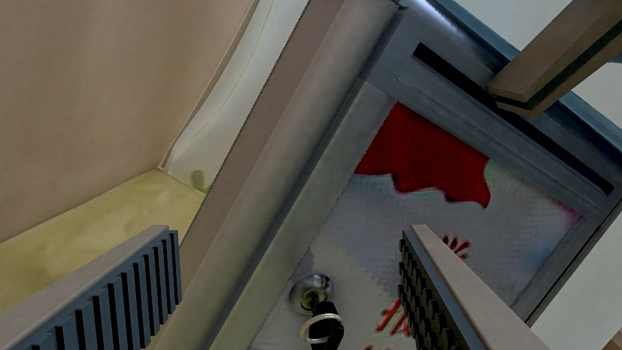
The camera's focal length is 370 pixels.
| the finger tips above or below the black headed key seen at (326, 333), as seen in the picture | above |
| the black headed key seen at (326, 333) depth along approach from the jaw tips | 4.3 cm |
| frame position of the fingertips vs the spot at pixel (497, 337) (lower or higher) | higher |
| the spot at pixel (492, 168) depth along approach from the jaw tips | 8.2 cm |
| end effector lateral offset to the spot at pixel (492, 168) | 8.9 cm right |
